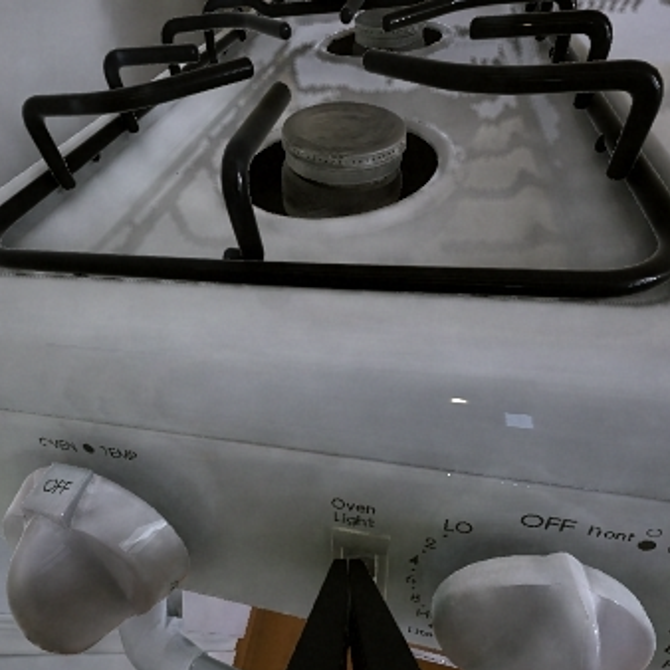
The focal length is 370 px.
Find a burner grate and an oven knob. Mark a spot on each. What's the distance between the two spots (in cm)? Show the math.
Burner grate: pixel (589, 82), depth ≈ 9.9 cm
Oven knob: pixel (115, 546), depth ≈ 10.2 cm
Difference in the image plane ≈ 18.0 cm
Depth difference = 10.2 - 9.9 = 0.3 cm
Distance = √(difference in the image plane² + depth difference²) = √(18.0² + 0.3²) = 18.0 cm
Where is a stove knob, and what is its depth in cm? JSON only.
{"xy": [548, 603], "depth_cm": 8.0}
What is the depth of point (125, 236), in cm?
16.9
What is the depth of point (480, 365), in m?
0.080
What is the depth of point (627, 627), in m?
0.081
